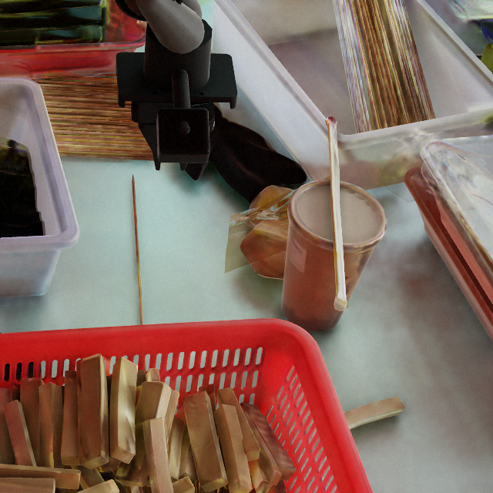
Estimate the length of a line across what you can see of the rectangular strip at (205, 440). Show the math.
Physical size ≈ 2.3 cm
Edges: (191, 444), (217, 438)
Size in pixels = sqrt((217 - 191)^2 + (444 - 438)^2) = 27 px
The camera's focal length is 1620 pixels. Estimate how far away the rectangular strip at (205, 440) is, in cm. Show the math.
Distance = focal length * physical size / size in pixels = 1620 * 2.3 / 27 = 138.0 cm
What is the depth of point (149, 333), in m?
1.367
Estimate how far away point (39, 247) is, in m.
1.452
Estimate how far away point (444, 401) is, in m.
1.518
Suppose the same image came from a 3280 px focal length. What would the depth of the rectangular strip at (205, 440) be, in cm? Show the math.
Distance = focal length * physical size / size in pixels = 3280 * 2.3 / 27 = 279.4 cm
